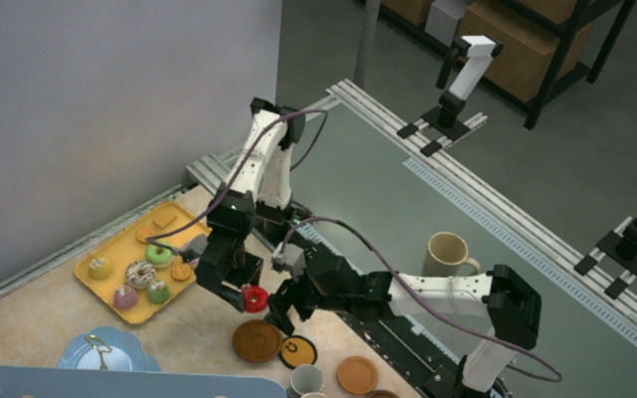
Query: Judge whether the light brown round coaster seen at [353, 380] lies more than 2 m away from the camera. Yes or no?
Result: No.
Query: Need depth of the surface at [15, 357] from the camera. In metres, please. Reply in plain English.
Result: Approximately 1.48 m.
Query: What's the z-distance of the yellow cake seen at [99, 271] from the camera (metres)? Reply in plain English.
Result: That's 1.61 m.
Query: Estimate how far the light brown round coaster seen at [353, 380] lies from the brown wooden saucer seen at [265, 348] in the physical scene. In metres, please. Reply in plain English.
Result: About 0.20 m apart.
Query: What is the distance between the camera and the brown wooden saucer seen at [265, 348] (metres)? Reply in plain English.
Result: Depth: 1.54 m.
